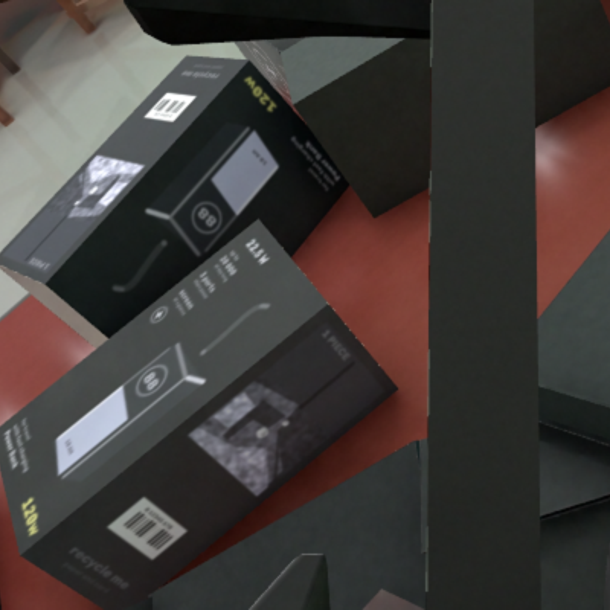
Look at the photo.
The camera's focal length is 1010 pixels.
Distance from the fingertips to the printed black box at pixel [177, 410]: 375 millimetres.
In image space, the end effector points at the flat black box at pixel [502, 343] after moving up.
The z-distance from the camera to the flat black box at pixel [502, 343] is 112 millimetres.
